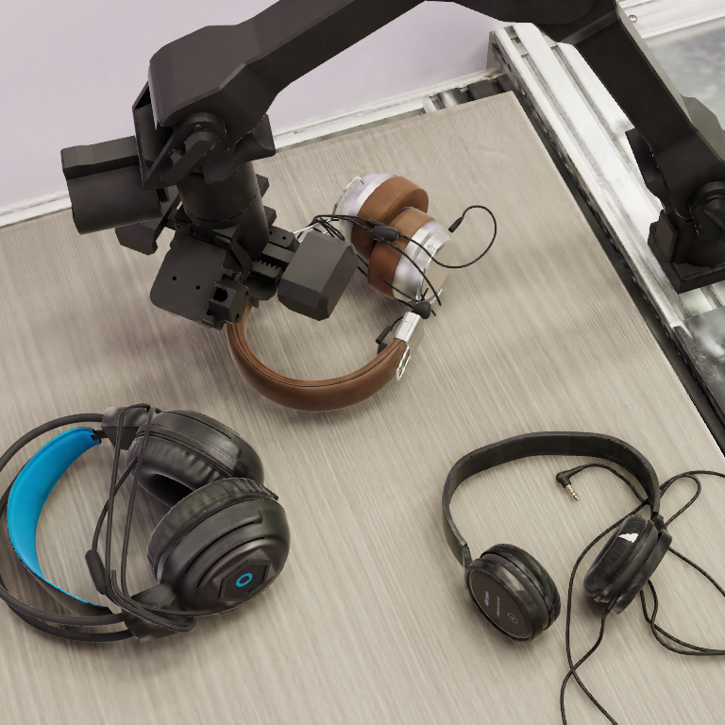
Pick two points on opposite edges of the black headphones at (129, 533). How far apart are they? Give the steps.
True size ≈ 17.6 cm
Edge pixels: (103, 414), (152, 639)
Size in pixels = sqrt((152 - 103)^2 + (639 - 414)^2) = 230 px
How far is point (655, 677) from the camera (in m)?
1.081
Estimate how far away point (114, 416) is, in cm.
114.4
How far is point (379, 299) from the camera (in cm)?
127.8
